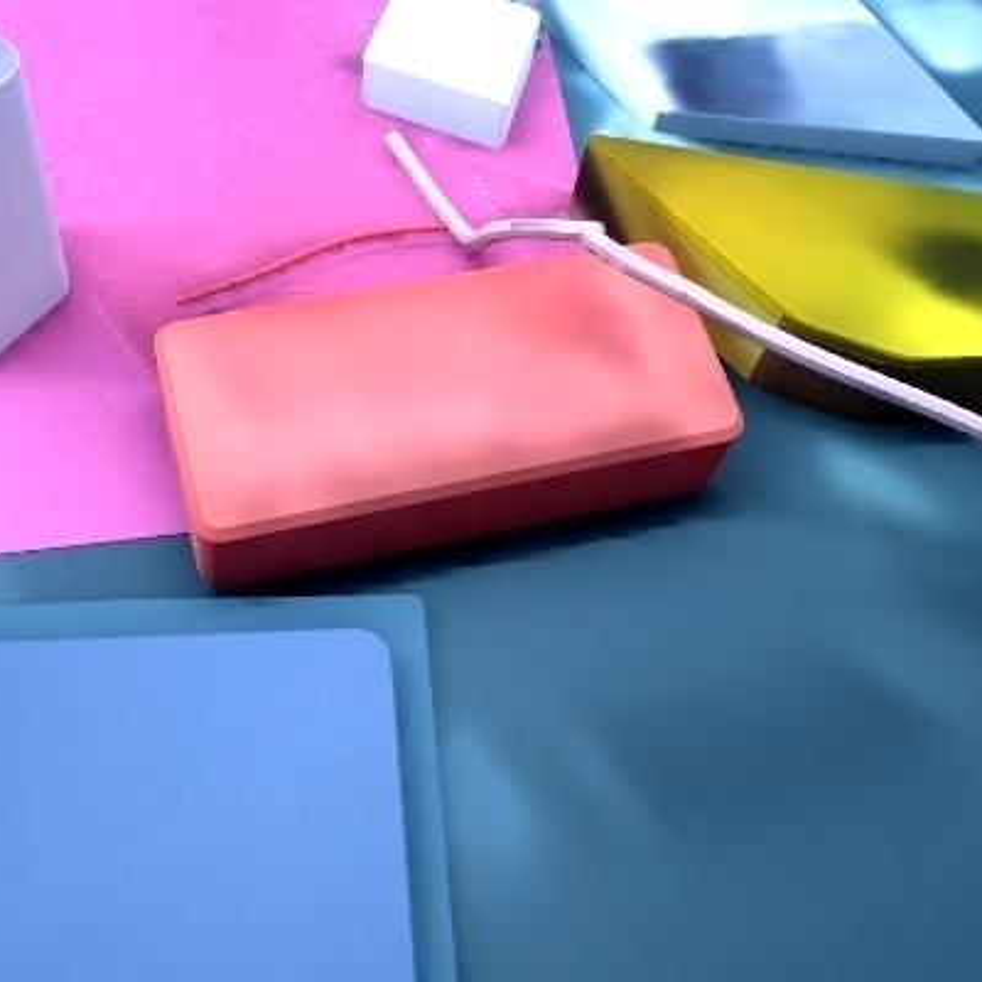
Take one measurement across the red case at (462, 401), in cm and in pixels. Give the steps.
Real span ≈ 17.5 cm
Edges: (174, 459), (713, 351)
Apparent span = sqrt((713 - 174)^2 + (459 - 351)^2) = 550 px
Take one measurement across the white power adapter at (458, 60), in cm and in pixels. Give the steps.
Real span ≈ 6.0 cm
Edges: (373, 32), (524, 82)
Apparent span = sqrt((524 - 373)^2 + (82 - 32)^2) = 159 px
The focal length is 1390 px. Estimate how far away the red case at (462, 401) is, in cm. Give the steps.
Depth = focal length * real span / apparent span = 1390 * 17.5 / 550 = 44.2 cm
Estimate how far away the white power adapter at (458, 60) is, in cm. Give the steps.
Depth = focal length * real span / apparent span = 1390 * 6.0 / 159 = 52.5 cm
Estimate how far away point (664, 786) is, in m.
0.422
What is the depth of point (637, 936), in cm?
40.0
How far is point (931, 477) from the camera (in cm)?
48.2
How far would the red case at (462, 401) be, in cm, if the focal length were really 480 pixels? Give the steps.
Depth = focal length * real span / apparent span = 480 * 17.5 / 550 = 15.3 cm
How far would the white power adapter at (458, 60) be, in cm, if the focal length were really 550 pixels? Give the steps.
Depth = focal length * real span / apparent span = 550 * 6.0 / 159 = 20.8 cm
